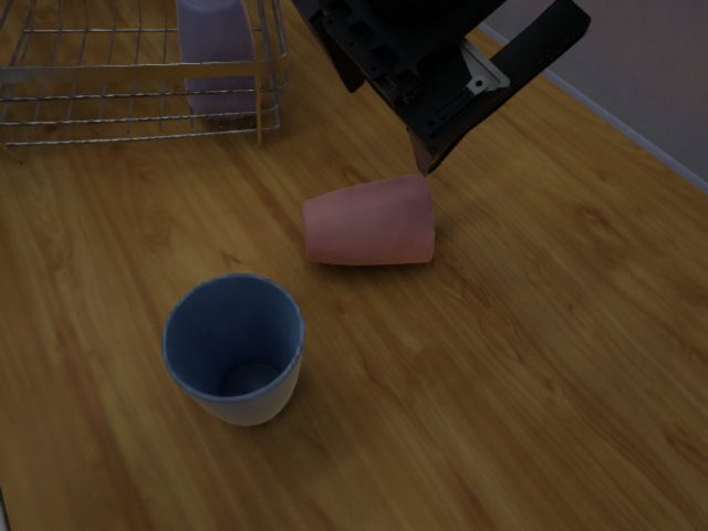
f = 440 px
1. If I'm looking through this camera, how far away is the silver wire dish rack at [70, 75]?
That's 355 millimeters.
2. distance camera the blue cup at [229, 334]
Looks like 316 millimeters.
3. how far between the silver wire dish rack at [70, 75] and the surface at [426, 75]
Around 301 millimeters, point to point.
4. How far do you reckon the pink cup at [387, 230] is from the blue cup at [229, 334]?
My estimate is 146 millimeters.
